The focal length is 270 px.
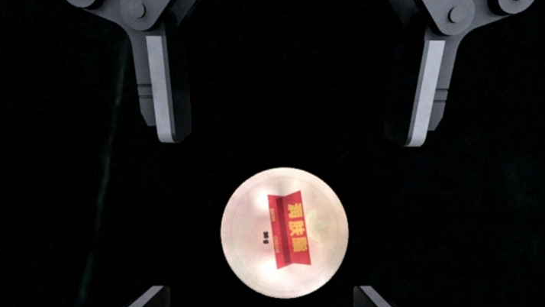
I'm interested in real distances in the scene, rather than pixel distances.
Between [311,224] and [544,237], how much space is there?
0.517 ft

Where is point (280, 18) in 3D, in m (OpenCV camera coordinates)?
(0.006, -0.098, 0.200)

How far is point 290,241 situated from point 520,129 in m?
0.18

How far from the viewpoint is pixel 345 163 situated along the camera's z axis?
0.616 feet

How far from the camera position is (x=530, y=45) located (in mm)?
199

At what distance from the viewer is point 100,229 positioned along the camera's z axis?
18.1cm

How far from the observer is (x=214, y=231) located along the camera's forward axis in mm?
181

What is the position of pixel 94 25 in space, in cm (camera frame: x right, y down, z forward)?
(-13.0, -9.3, 19.8)

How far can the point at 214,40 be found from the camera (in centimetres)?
19.8

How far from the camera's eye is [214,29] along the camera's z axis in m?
0.20

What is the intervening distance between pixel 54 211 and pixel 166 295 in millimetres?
119

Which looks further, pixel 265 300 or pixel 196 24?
pixel 196 24

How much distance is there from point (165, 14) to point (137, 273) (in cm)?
16.1

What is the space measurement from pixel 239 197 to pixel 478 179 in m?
0.16

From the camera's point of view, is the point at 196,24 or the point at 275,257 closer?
the point at 275,257

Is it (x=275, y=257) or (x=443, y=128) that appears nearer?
(x=275, y=257)

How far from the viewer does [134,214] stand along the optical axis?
7.18 inches

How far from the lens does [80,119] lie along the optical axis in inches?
7.48

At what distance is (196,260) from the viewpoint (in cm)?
17.9

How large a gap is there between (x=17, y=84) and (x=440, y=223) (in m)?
0.31

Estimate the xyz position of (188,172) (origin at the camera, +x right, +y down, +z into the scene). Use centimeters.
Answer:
(-5.7, 1.3, 18.6)
